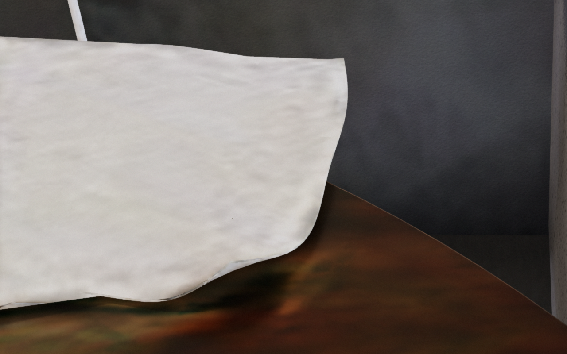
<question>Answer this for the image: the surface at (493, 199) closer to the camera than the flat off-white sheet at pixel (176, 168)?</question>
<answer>no</answer>
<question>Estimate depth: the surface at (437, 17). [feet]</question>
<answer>4.1 feet</answer>
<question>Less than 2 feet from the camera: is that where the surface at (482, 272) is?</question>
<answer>yes</answer>
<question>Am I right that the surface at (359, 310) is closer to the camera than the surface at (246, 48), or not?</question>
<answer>yes</answer>
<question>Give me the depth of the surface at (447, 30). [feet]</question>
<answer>4.1 feet</answer>
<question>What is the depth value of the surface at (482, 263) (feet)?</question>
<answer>4.5 feet</answer>
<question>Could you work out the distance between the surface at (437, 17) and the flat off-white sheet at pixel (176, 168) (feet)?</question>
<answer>3.1 feet</answer>
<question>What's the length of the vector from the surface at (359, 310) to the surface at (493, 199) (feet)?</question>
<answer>3.6 feet</answer>
